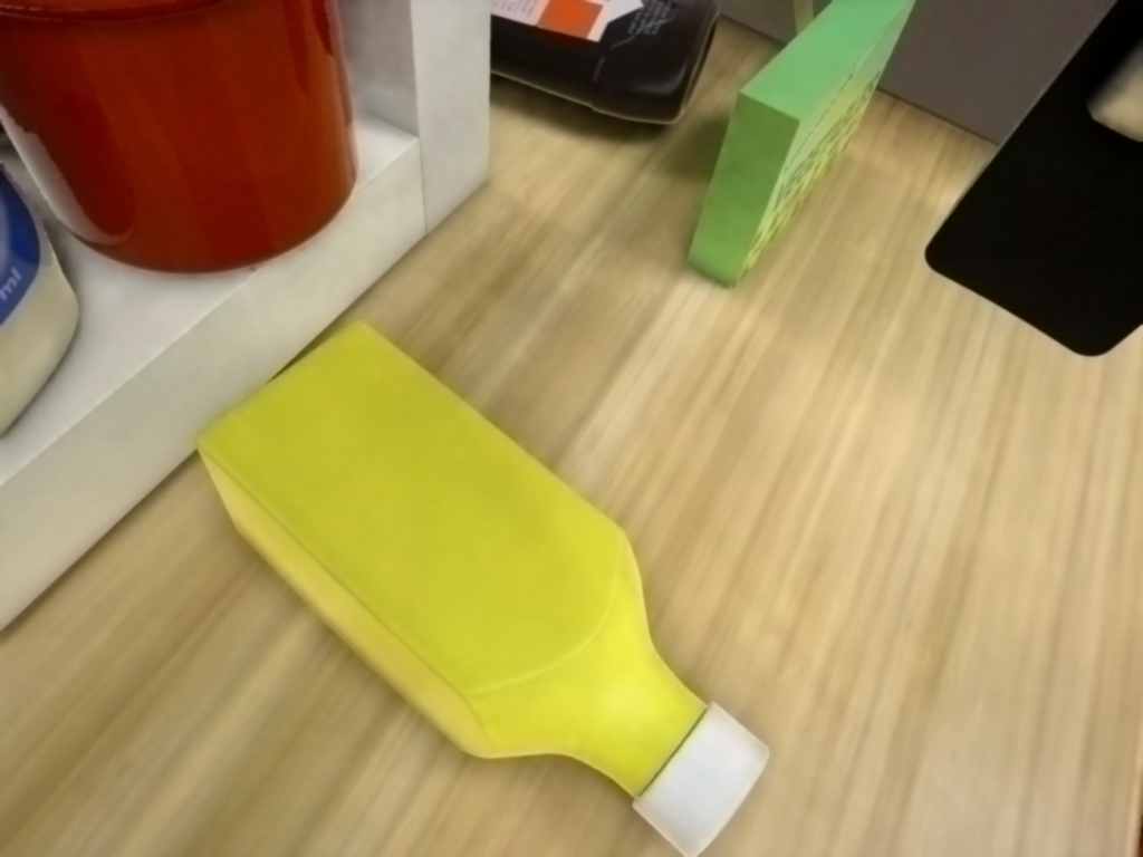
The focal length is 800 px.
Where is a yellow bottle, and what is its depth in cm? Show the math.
Location: (339, 454)
Opposite edges: (370, 666), (549, 470)
Apparent size = √((549 - 370)² + (666 - 470)²) = 265 px
True size ≈ 6.1 cm
Depth = focal length × true size / apparent size = 800 × 6.1 / 265 = 18.4 cm
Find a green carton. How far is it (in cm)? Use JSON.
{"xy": [793, 109], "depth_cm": 21.8}
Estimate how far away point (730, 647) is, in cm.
20.2
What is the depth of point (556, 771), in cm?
18.2
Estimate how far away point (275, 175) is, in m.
0.184
